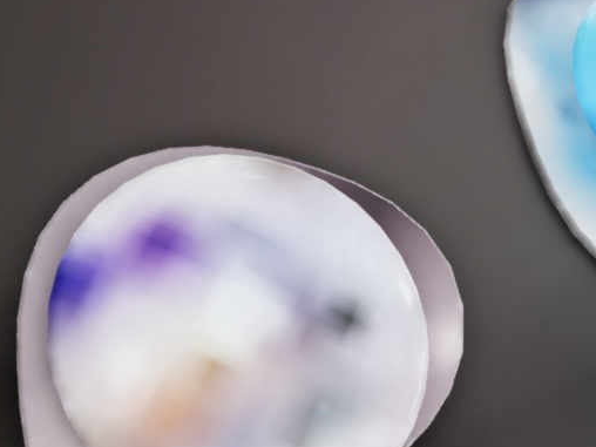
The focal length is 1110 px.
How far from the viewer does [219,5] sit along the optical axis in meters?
0.170

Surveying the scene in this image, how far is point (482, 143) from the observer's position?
0.570ft

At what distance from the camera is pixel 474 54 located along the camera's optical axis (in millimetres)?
180

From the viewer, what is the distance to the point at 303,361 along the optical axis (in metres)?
0.145

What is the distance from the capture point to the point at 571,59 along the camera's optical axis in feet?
0.600

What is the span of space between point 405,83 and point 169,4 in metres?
0.038

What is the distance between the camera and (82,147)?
155 mm

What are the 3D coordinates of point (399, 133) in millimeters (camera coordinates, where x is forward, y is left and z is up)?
(170, -15, 14)

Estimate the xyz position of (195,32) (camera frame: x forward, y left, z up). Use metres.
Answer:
(0.167, 0.015, 0.028)

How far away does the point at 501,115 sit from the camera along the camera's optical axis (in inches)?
6.96

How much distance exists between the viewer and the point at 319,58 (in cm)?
17.2

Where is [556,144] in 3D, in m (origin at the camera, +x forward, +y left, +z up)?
(0.175, -0.040, 0.012)

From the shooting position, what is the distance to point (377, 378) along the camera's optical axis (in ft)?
0.486

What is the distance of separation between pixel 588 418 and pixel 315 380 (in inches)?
1.71
